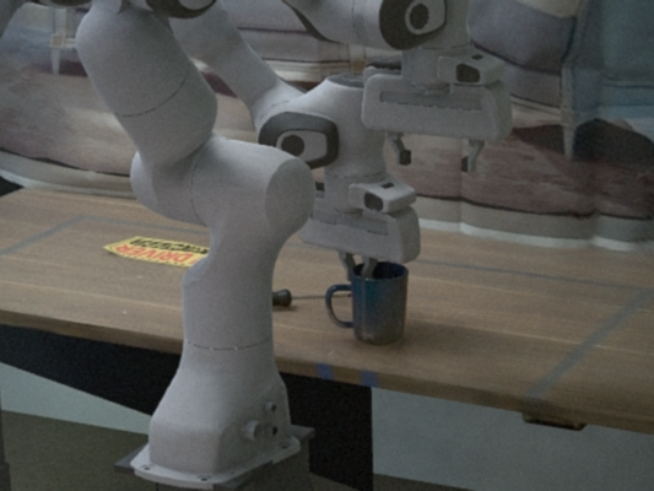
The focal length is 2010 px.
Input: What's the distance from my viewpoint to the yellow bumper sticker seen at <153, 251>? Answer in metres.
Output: 3.30 metres
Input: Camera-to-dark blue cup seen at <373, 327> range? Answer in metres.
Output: 2.83 metres
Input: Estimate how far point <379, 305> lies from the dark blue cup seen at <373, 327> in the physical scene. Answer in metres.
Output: 0.04 metres
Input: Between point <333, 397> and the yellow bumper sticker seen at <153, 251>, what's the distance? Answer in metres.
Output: 0.61 metres
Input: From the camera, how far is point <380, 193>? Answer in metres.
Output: 2.77 metres
